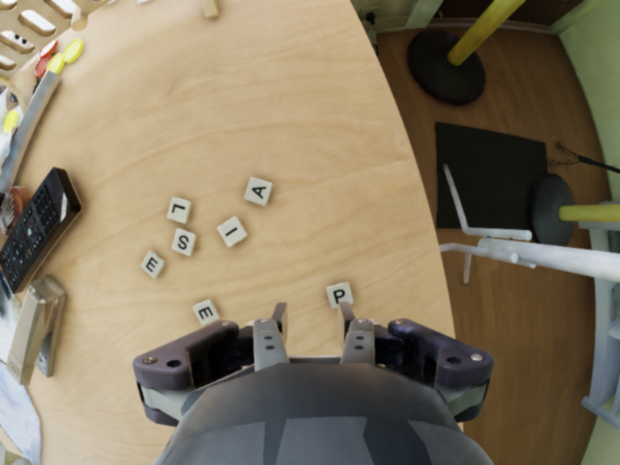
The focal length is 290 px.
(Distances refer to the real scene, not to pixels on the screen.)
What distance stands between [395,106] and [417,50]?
964 millimetres

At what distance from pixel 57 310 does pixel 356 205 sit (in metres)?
0.323

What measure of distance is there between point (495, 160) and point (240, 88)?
1.096 m

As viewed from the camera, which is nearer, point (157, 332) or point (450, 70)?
point (157, 332)

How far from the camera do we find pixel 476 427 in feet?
3.356

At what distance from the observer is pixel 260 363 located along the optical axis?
0.086 metres

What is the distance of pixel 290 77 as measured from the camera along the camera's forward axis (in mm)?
221

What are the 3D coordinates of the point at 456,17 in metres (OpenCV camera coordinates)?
(0.634, -0.931, 0.894)

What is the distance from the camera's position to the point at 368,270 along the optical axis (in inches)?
9.03

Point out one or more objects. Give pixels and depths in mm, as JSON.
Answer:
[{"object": "remote control", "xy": [22, 257], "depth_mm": 199}, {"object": "white coat stand", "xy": [529, 257], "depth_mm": 407}, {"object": "letter tile", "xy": [256, 192], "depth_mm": 221}]

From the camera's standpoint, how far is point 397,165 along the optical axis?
8.88 inches

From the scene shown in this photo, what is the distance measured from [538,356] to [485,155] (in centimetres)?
100.5

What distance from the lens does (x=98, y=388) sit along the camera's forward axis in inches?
9.19

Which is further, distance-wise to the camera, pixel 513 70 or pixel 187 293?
pixel 513 70

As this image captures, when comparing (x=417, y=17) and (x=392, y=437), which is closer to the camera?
(x=392, y=437)

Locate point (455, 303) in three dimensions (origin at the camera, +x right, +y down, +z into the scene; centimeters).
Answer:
(55.7, 27.0, 98.8)

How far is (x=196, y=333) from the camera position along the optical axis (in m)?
0.117

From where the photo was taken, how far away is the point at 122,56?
0.217 meters
